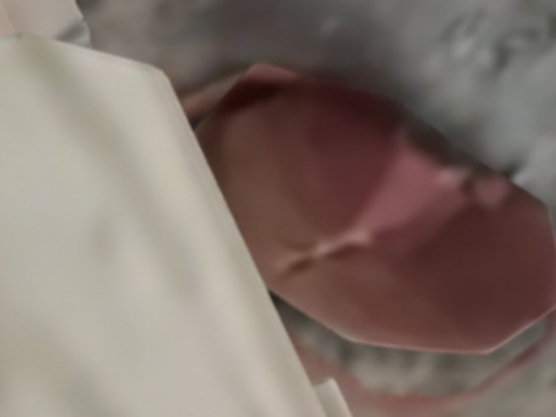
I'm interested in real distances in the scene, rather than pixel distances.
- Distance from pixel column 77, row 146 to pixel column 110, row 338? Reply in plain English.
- My estimate is 1.1 inches.
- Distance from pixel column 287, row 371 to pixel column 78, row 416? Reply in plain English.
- My estimate is 1.1 inches.
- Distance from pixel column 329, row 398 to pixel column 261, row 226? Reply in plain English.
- My estimate is 8.1 inches.
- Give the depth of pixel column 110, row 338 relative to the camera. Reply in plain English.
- 12.1 inches.
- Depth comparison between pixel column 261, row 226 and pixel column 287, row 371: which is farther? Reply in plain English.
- The farther one is pixel column 261, row 226.
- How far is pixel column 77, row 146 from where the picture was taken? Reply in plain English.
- The camera is 12.4 inches from pixel column 77, row 146.
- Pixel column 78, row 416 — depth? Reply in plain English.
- I'd estimate 11.9 inches.
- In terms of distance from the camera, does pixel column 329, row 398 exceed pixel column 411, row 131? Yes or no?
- no
